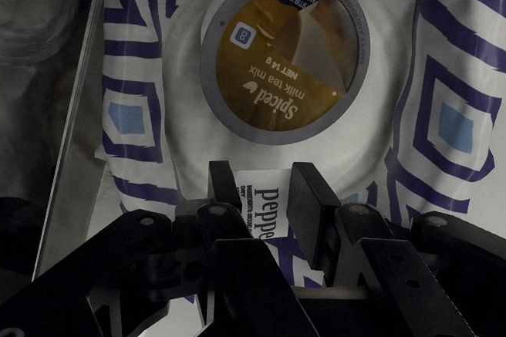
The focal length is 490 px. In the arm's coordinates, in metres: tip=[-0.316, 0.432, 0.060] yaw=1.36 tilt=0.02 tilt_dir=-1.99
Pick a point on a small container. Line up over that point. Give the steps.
Small container: pixel (295, 38)
Where the gripper would land: (246, 158)
Offset right in the image ≈ 0.013 m
Offset up in the image ≈ 0.048 m
Image right, in the arm's axes = (cos(yaw), sin(yaw)) = (cos(1.36), sin(1.36)) = (0.209, 0.978)
Image up, in the arm's axes = (-sin(yaw), cos(yaw)) = (-0.978, 0.209)
Move = offset right × image right + offset up × image up = 0.013 × (0.209, 0.978) + 0.048 × (-0.978, 0.209) = (-0.044, 0.023) m
Target = tip + move = (-0.316, 0.432) + (-0.044, 0.023) = (-0.360, 0.455) m
Distance to move = √((-0.044)² + 0.023²) = 0.050 m
Lined up before moving (within 0.02 m)? 0.050 ≥ 0.02, so no
